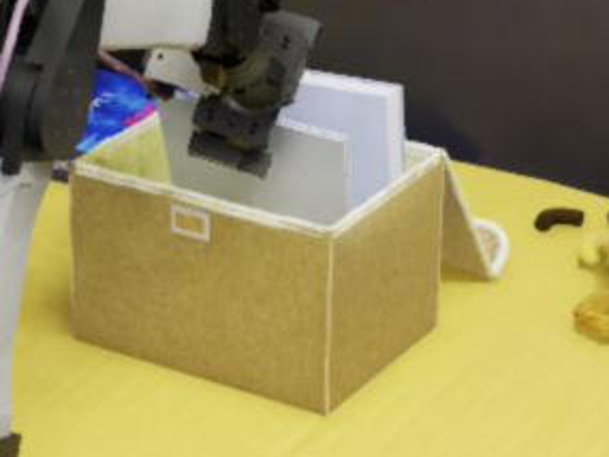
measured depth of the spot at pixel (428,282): 7.5 ft
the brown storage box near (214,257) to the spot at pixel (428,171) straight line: 0.7 ft
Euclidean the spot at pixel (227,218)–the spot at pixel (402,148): 0.6 ft
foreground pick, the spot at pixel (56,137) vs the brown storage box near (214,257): the spot at pixel (56,137)
